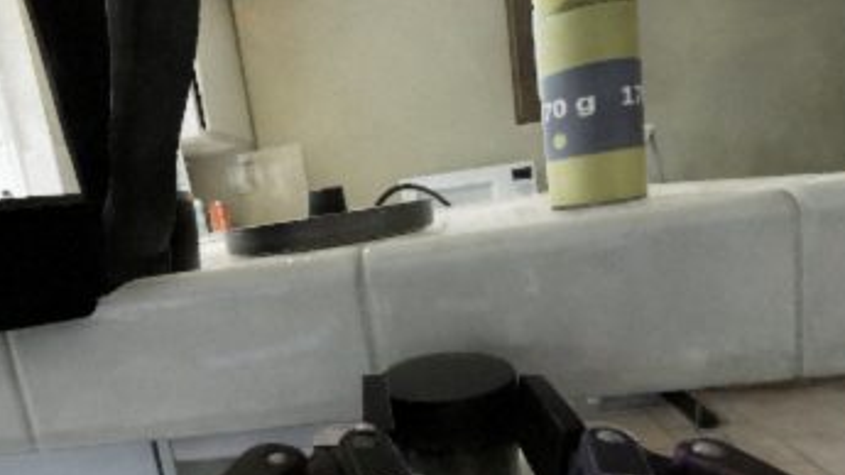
The length of the yellow cylindrical container at (574, 72) is what, in centimetres? No need to be exact. Digits only.

11

